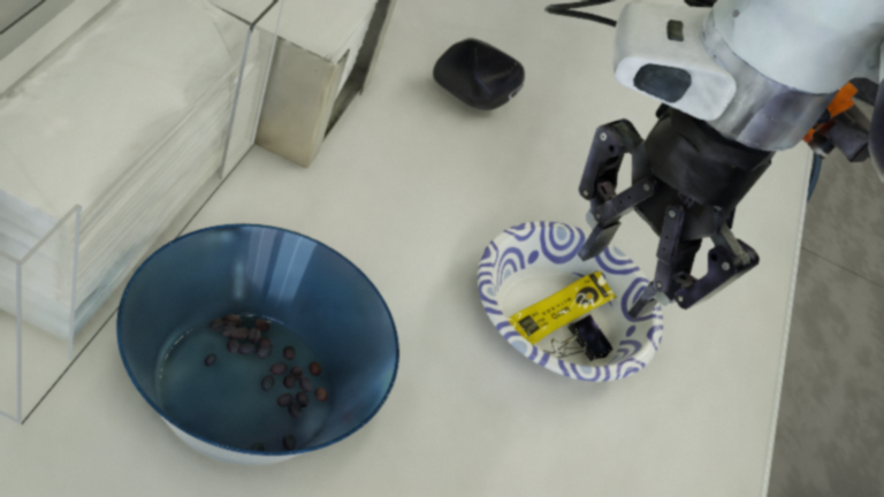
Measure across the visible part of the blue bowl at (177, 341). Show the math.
Actual span ≈ 17.0 cm
Edge pixels: (132, 381), (383, 298)
Span in pixels = √((383 − 132)² + (381 − 298)²) = 264 px
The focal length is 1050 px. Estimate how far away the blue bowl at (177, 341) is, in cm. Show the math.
Distance = focal length × actual span ÷ span in pixels = 1050 × 17.0 ÷ 264 = 67.6 cm
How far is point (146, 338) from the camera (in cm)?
66.7
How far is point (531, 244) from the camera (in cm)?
83.7
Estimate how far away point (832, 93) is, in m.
0.597
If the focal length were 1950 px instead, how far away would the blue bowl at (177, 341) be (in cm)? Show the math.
Distance = focal length × actual span ÷ span in pixels = 1950 × 17.0 ÷ 264 = 125.6 cm
